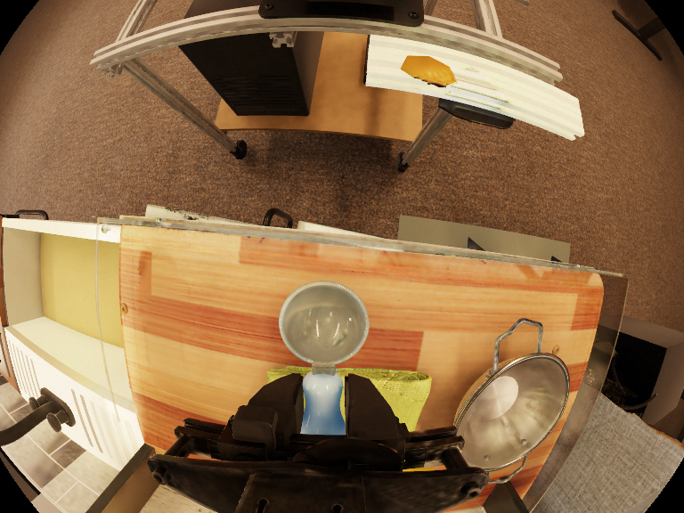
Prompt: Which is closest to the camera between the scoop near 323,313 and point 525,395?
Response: scoop near 323,313

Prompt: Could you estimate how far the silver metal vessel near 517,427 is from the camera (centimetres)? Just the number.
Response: 15.1

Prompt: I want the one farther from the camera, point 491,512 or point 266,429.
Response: point 491,512

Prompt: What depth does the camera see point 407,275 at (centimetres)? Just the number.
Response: 15.5

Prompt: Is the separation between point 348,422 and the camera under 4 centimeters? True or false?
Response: False

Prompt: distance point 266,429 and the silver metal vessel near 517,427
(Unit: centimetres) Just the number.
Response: 19.7

